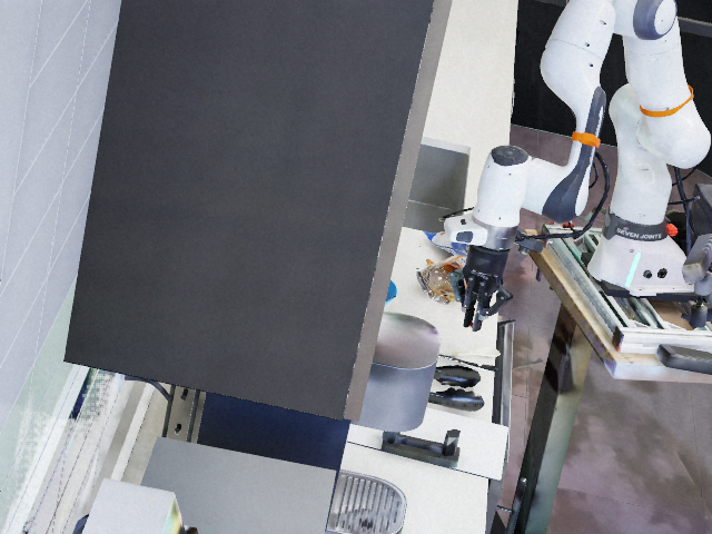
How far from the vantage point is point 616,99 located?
4594 mm

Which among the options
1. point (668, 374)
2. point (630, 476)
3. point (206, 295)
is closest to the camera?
point (206, 295)

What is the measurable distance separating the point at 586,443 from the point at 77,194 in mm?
3662

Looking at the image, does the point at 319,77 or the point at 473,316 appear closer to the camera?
the point at 319,77

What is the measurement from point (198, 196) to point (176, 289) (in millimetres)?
119

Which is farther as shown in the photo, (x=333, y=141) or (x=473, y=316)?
(x=473, y=316)

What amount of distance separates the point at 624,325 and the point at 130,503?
1977 millimetres

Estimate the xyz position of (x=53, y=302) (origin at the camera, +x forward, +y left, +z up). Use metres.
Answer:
(2.469, 0.325, -0.038)

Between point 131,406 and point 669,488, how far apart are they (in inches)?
98.27

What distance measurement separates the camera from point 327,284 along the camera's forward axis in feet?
8.549

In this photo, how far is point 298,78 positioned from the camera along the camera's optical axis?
2.511 metres

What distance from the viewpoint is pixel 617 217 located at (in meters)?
4.600

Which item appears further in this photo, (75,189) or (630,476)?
(630,476)

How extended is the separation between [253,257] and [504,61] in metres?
3.399

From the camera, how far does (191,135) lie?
254.8cm

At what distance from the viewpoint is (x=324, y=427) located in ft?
11.422

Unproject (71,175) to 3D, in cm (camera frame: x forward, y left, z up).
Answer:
(239.1, 29.6, 9.6)

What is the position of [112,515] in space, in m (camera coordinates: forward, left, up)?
(2.682, 0.284, -0.290)

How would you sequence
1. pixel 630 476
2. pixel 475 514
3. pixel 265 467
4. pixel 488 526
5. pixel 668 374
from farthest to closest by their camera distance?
1. pixel 630 476
2. pixel 668 374
3. pixel 488 526
4. pixel 475 514
5. pixel 265 467

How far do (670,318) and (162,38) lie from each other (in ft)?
7.675

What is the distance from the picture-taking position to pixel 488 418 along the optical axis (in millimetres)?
4082

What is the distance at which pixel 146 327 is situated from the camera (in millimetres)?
2646

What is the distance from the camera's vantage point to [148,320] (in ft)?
8.671
